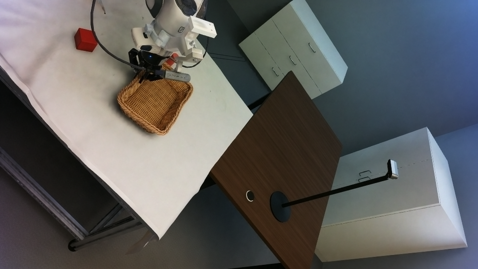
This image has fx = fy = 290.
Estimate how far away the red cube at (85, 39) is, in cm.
97.2
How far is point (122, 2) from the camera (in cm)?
114.6
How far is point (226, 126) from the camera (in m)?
1.306
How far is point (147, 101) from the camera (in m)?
1.026
